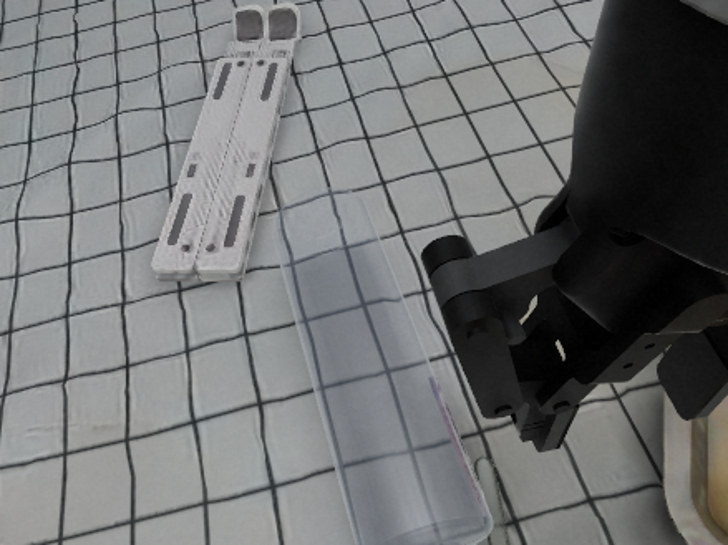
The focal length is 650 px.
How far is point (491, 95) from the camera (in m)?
0.500
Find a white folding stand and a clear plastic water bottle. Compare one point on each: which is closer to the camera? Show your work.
White folding stand: pixel (239, 176), depth ≈ 46.5 cm
Clear plastic water bottle: pixel (355, 353), depth ≈ 31.8 cm
Compare the depths: 31.8 < 46.5
Closer to the camera: clear plastic water bottle
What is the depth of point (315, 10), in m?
0.593
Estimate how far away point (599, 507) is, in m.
0.318
